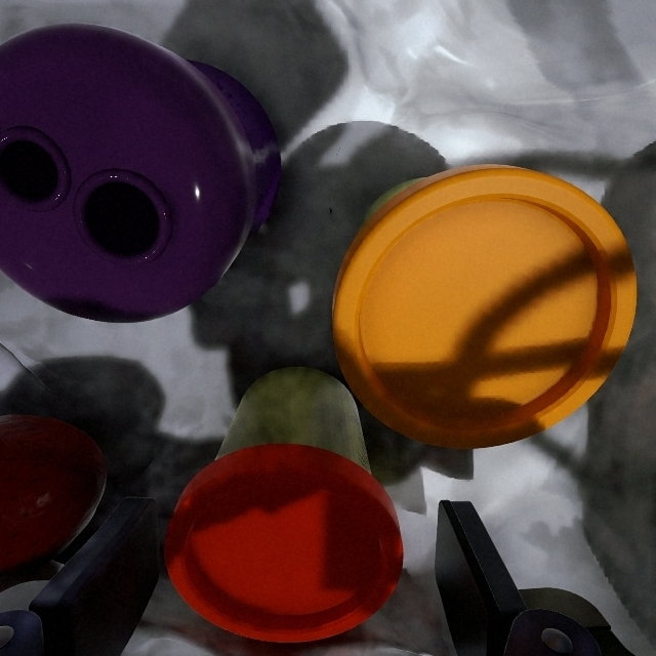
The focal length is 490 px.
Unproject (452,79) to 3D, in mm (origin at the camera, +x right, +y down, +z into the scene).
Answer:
(28, -57, 111)

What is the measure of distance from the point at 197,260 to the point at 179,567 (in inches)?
2.68

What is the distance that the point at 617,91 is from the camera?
3.86 inches

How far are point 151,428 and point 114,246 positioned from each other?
0.101 metres

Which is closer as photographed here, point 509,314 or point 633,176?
point 509,314

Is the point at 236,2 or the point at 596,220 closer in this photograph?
the point at 596,220

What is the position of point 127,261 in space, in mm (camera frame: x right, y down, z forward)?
(-29, -10, 71)

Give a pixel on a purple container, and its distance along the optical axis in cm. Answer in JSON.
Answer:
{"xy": [94, 111], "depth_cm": 6.5}

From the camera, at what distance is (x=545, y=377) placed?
89 mm

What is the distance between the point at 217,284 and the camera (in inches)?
5.43

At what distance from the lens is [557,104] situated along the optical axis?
103 millimetres

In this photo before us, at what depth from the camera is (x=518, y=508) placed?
0.125 metres

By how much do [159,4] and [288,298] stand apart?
77 millimetres

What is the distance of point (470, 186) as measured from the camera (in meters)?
0.072

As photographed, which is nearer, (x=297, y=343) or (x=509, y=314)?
(x=509, y=314)

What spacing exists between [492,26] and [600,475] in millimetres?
105

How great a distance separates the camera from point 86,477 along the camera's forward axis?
4.98 inches

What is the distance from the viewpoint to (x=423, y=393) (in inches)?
3.57
